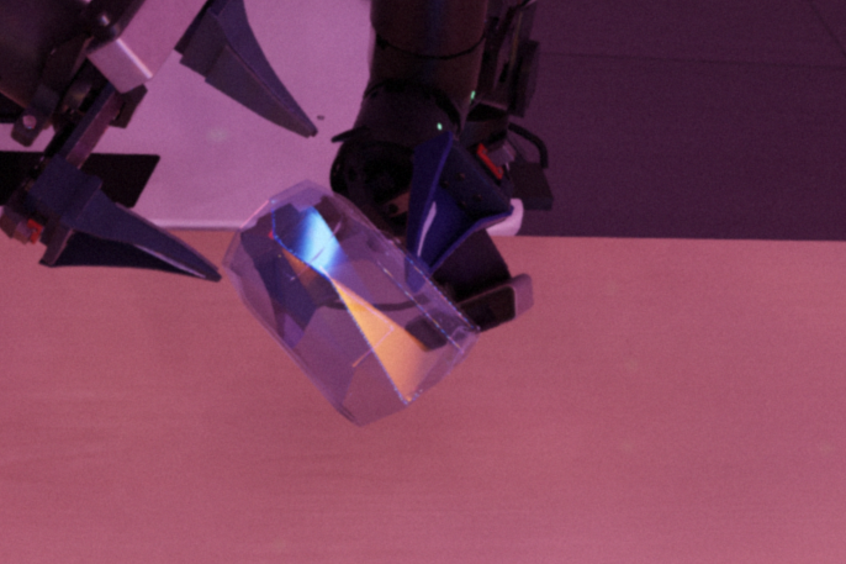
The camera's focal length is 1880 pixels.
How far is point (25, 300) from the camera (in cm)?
111.4
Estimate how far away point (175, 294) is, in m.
1.143
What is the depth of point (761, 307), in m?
1.241
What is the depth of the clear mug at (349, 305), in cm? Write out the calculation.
Physical size ~ 12.1 cm
Edge pixels: (259, 208), (427, 389)
Size in the image = sqrt((427 - 259)**2 + (389 - 208)**2) = 247 px
Depth = focal length * physical size / size in the image = 1880 * 12.1 / 247 = 92.1 cm
